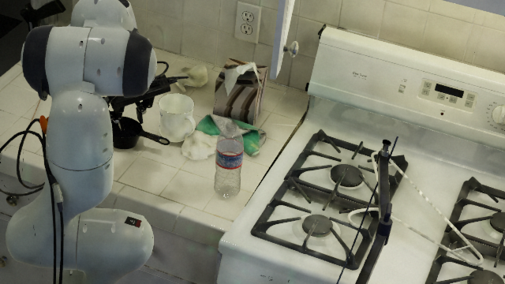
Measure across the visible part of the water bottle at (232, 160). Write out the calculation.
Actual span: about 6.3 cm
Edge pixels: (215, 159), (242, 161)
Span in pixels = sqrt((242 - 215)^2 + (161 - 159)^2) = 27 px
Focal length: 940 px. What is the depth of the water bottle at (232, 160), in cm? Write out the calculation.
Depth = focal length * actual span / span in pixels = 940 * 6.3 / 27 = 219.3 cm
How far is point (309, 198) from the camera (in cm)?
227.6
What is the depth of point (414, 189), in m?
2.321
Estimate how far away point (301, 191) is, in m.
2.223
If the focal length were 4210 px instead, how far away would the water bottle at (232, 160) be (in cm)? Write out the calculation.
Depth = focal length * actual span / span in pixels = 4210 * 6.3 / 27 = 982.3 cm
